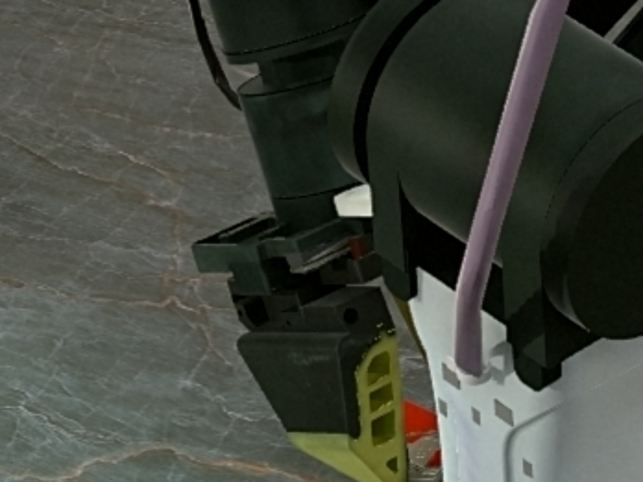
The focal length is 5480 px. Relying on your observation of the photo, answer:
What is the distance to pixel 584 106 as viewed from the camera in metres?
1.337

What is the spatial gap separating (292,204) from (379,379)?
66 mm

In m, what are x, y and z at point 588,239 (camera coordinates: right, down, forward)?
(0.065, 0.000, 1.328)

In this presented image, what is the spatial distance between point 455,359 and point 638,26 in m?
0.111

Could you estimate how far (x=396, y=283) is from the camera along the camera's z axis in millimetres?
1402

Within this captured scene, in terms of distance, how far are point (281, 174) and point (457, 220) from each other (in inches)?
18.68

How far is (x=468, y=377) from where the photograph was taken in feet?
4.542

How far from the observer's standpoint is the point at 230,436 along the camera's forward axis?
76.11 inches

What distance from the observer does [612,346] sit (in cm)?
137.4

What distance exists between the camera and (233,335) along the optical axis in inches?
78.26

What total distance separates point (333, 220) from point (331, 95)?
17.31 inches

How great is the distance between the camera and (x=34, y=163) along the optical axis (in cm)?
207.9

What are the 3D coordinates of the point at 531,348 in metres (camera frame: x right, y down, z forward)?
(0.052, 0.027, 1.361)

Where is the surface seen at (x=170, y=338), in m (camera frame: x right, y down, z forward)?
(-0.054, 0.035, 1.983)

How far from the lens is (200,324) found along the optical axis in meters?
1.993

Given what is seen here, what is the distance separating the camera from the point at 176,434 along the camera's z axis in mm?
1932
